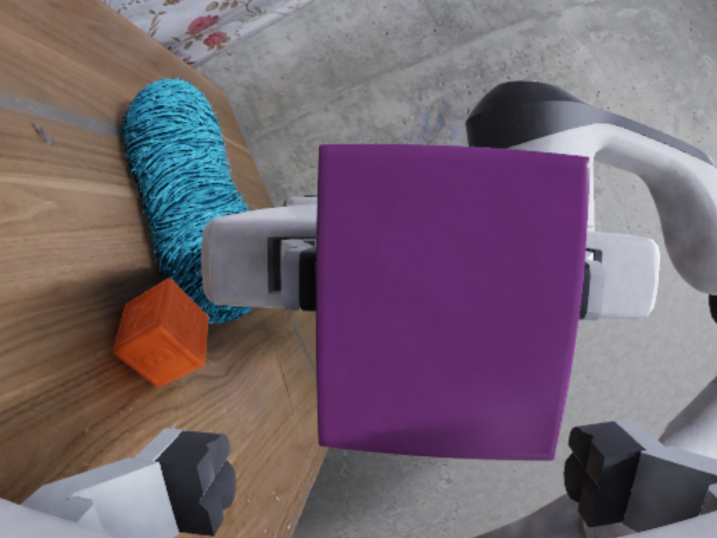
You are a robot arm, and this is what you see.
the surface at (506, 393) z-depth - 10.8 centimeters
the orange block seen at (160, 334) z-depth - 28.9 centimeters
the surface at (664, 86) z-depth - 80.5 centimeters
the surface at (537, 196) z-depth - 10.2 centimeters
the surface at (462, 33) z-depth - 86.5 centimeters
the surface at (327, 531) z-depth - 97.5 centimeters
measured depth of the surface at (200, 230) - 38.4 centimeters
the surface at (567, 42) range from camera - 83.3 centimeters
